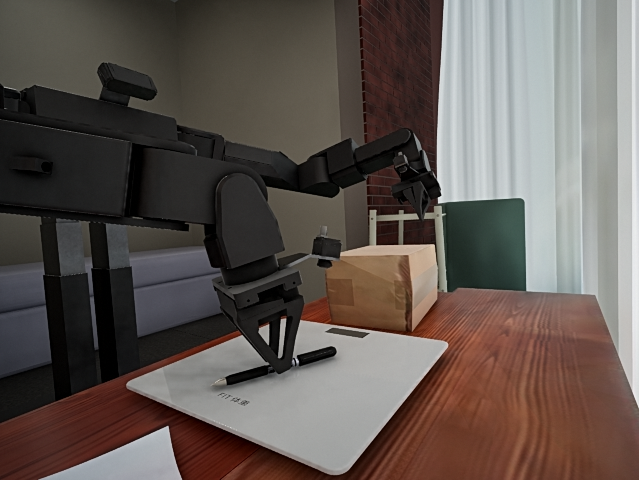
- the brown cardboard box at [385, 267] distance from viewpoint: 54.7 cm.
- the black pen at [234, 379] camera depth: 35.2 cm.
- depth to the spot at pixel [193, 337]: 216.3 cm.
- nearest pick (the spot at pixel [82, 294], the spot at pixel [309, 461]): The spot at pixel [309, 461].
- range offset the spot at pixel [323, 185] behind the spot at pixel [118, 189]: 70.6 cm.
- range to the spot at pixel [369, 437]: 25.9 cm.
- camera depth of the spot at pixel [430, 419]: 31.0 cm.
